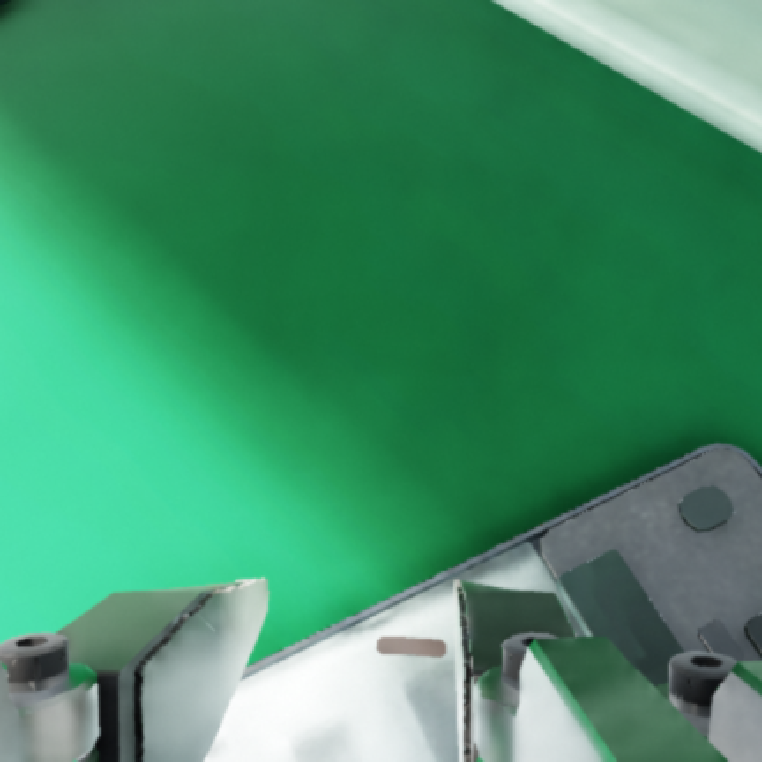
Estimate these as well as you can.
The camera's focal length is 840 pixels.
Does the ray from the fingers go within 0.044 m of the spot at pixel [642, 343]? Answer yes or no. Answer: No
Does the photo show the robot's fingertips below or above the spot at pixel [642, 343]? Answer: Below
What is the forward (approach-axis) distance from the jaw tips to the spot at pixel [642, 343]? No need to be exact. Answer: About 0.06 m
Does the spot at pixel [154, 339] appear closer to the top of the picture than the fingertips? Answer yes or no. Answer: Yes
